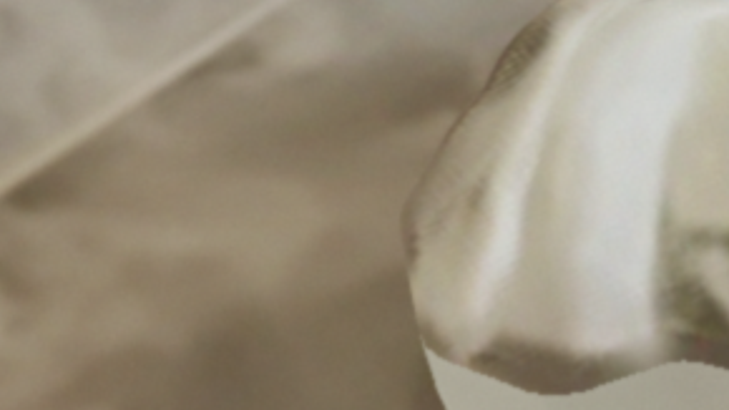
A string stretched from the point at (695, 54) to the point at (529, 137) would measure 0.05 m.
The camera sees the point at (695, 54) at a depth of 1.40 m.
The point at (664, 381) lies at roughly 1.39 m from the camera.
